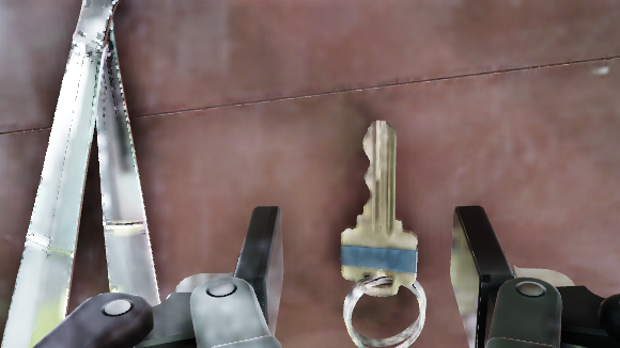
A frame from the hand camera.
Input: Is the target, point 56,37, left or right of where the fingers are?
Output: Left.
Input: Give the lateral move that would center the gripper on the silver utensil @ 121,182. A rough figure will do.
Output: Left 6 centimeters.
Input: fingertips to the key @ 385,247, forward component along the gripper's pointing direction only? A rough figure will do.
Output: About 1 centimeter.
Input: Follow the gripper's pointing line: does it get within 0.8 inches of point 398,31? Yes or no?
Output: No.
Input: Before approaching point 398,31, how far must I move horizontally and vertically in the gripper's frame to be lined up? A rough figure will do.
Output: Go 1 centimeter right and 5 centimeters up.
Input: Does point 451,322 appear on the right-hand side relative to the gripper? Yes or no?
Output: Yes.
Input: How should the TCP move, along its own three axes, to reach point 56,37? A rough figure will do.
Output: The fingertips will meet point 56,37 after a gripper-frame move of 8 centimeters left, 5 centimeters up and 1 centimeter forward.
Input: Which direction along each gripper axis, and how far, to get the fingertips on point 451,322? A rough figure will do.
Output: Move 3 centimeters right, 4 centimeters down and 2 centimeters forward.
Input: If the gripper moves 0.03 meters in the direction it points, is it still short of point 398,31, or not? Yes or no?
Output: No.
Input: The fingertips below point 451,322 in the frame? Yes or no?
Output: No.
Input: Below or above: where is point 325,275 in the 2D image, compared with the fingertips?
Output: In the 2D image, point 325,275 is below the fingertips.
